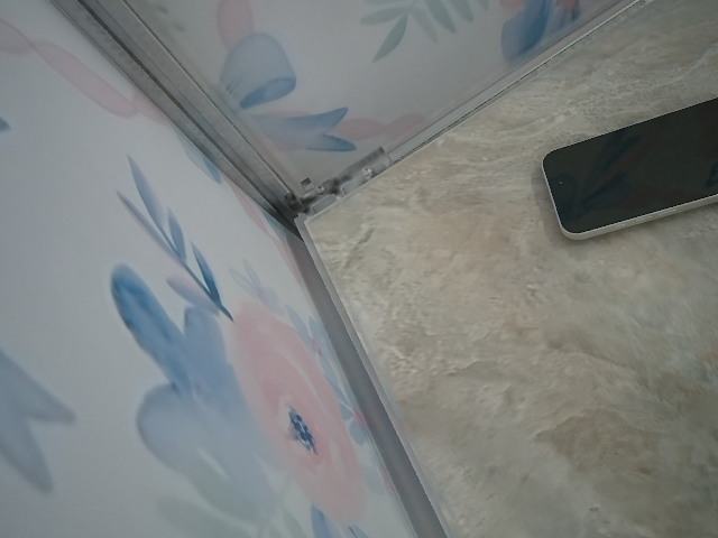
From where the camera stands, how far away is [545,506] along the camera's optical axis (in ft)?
1.177

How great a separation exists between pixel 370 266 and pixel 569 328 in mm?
152

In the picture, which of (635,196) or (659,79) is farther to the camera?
(659,79)

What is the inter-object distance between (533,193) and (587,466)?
0.189 meters

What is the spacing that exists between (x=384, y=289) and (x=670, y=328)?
188 mm

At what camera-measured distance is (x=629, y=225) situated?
41.1 centimetres

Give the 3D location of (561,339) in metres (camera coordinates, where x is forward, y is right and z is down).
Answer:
(0.399, 0.124, 0.043)

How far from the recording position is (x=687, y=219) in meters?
0.402

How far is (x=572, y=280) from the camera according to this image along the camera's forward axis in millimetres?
414

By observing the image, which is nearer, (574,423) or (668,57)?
(574,423)

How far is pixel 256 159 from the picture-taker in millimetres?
517

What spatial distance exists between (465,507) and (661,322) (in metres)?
0.157

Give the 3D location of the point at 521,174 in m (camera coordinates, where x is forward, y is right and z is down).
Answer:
(0.467, 0.116, -0.068)

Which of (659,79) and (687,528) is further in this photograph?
(659,79)

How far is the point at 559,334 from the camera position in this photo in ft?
1.316

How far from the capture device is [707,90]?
0.438m

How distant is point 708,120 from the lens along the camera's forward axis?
0.417 metres
